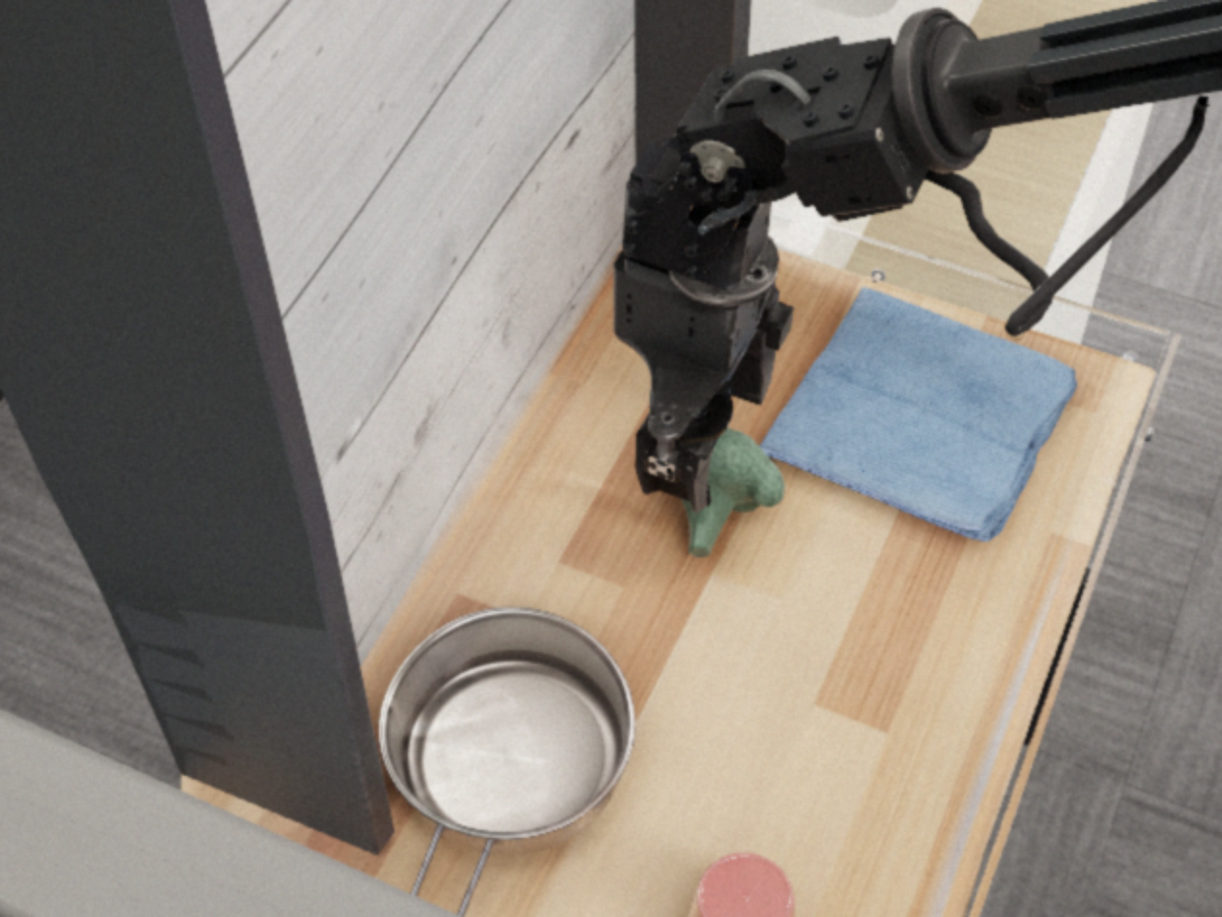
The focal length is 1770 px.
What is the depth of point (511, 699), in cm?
69.5
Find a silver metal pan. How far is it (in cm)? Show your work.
Pixel: (513, 743)
Edge pixels: (408, 802), (612, 657)
Apparent size = √((612 - 408)² + (802 - 657)²) = 250 px
True size ≈ 9.5 cm
Distance from the camera = focal length × true size / apparent size = 1770 × 9.5 / 250 = 67.3 cm
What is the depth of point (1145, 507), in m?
1.476
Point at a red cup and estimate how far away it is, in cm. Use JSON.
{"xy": [739, 906], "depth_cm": 58.8}
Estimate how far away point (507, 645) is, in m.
0.698
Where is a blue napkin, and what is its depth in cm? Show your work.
Pixel: (859, 428)
Edge pixels: (812, 366), (1036, 458)
Apparent size = √((1036 - 812)² + (458 - 366)²) = 242 px
True size ≈ 10.5 cm
Distance from the camera = focal length × true size / apparent size = 1770 × 10.5 / 242 = 76.8 cm
